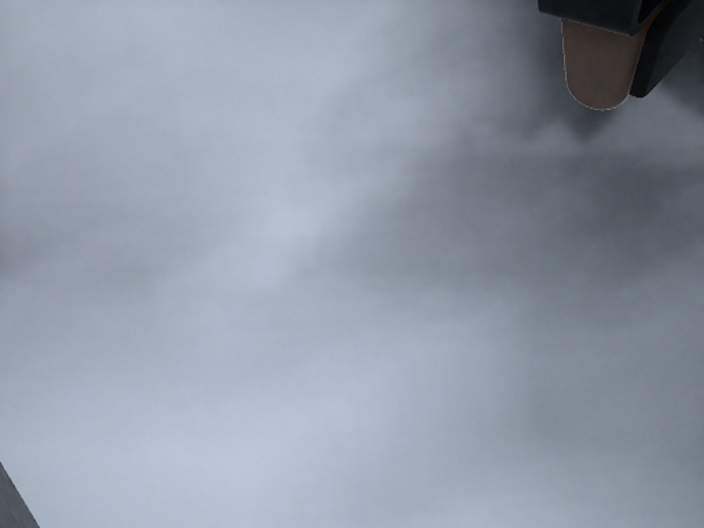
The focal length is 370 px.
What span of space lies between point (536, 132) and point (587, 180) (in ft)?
0.066

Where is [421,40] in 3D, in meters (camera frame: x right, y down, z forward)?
(0.020, -0.065, 0.108)

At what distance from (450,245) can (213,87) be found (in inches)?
3.34

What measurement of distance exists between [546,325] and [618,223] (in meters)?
0.036

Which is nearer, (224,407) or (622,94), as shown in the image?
(622,94)

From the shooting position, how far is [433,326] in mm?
110

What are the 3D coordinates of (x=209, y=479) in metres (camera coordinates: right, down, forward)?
(-0.044, 0.066, 0.114)

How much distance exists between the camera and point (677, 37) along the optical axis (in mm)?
77

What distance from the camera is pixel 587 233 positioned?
0.108m

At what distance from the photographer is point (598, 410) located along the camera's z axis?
0.356 ft

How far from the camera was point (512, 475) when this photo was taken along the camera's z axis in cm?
11.0

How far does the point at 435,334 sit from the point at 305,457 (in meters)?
0.054

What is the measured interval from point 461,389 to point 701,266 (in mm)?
78

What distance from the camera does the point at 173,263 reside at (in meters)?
0.113

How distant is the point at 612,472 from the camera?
10.9 centimetres

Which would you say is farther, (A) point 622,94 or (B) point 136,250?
(B) point 136,250

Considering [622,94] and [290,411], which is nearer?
[622,94]

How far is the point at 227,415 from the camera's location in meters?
0.113

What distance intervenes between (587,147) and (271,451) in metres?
0.130

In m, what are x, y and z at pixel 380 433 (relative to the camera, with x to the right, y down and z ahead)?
(0.008, 0.051, 0.111)

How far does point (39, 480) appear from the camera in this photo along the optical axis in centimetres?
11.6
